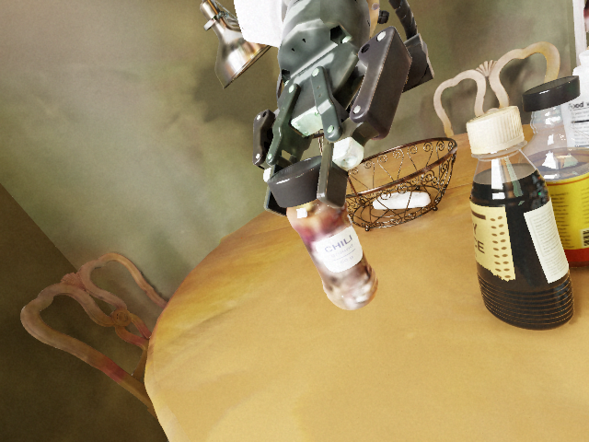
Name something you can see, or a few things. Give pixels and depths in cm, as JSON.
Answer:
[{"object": "dark sauce bottle", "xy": [523, 230], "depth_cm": 20.5}, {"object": "wire basket", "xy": [415, 174], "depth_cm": 42.6}, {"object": "jar", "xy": [337, 255], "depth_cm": 17.5}, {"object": "floor lamp", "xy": [232, 63], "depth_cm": 65.3}, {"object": "chair", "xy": [34, 321], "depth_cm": 72.1}]

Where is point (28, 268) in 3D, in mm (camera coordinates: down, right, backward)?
(178, -998, -913)

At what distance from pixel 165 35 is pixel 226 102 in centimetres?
34.1

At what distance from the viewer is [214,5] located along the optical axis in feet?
2.121

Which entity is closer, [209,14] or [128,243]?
[209,14]

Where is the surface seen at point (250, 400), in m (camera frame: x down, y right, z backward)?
(0.229, -0.056, -0.310)

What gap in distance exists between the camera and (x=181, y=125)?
110.7 cm

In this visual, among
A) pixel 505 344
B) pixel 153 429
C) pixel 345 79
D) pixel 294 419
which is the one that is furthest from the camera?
pixel 153 429

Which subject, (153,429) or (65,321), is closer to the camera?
(65,321)

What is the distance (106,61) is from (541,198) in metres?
1.400

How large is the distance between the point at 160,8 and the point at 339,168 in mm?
1319

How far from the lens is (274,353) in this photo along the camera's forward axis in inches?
14.26

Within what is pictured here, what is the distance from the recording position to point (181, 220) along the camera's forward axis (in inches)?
46.97

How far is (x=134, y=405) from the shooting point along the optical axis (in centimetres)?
103.8

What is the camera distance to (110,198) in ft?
3.592

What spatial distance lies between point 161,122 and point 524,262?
1272mm

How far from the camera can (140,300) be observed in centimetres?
122.2

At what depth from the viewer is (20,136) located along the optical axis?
0.969 m
